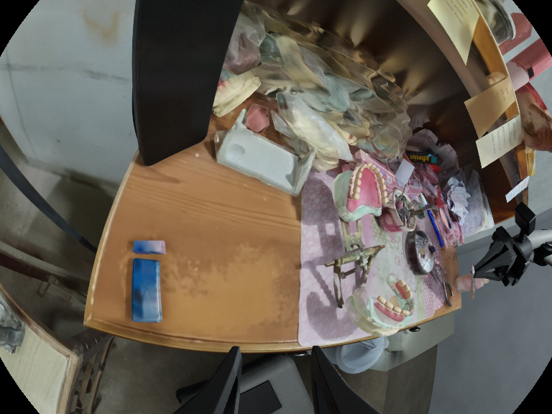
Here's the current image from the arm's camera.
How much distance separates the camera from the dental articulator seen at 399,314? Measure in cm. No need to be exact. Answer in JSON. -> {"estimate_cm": 16}
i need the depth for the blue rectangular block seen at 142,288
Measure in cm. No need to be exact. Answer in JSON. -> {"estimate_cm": 14}
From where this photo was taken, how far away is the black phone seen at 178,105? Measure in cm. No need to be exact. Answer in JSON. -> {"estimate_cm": 15}
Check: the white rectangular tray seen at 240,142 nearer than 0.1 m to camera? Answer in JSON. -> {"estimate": false}
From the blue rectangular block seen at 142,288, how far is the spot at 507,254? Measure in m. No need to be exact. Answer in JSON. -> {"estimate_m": 0.49}
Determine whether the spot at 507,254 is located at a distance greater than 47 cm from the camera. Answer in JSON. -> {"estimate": false}
